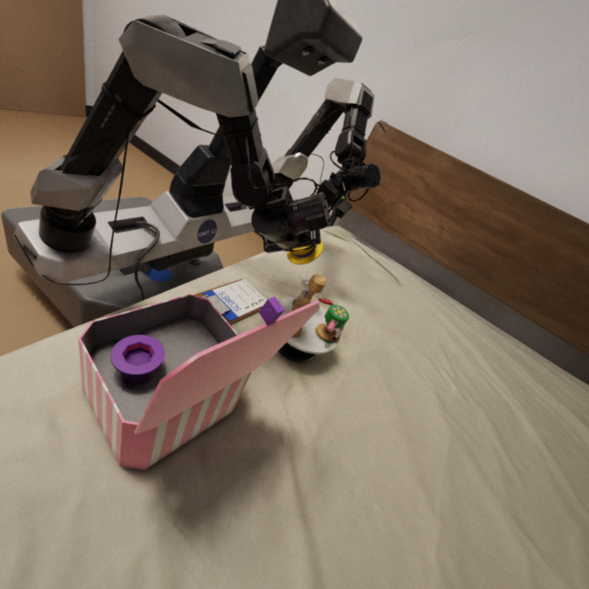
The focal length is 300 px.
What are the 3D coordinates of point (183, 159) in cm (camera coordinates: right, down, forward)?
(-80.9, -98.3, 211.4)

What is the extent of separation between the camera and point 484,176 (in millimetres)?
1207

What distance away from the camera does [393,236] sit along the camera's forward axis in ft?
5.077

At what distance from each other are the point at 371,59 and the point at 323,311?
1243 millimetres

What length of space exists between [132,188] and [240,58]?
5.950 ft

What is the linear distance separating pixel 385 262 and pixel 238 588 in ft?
4.064

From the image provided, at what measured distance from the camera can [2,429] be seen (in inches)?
16.64

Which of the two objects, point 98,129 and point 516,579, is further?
point 516,579

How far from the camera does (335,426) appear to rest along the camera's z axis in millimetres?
639

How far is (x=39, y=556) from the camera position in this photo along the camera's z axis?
1.155 ft

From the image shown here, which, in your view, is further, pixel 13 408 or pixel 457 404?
pixel 457 404

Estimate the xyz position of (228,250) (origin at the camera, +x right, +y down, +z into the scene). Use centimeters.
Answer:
(-38.7, -25.5, 172.0)

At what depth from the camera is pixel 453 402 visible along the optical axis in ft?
2.756

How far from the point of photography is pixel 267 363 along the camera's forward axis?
0.695 m

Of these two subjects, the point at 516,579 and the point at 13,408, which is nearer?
the point at 13,408

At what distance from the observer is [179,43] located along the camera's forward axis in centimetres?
31.1

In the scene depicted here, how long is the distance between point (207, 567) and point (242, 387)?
9.32 inches

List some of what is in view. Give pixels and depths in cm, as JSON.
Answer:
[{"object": "clipboard", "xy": [217, 301], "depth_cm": 75.8}, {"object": "hat box", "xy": [134, 420], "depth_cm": 43.0}, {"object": "score card", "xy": [237, 299], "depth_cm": 80.4}]
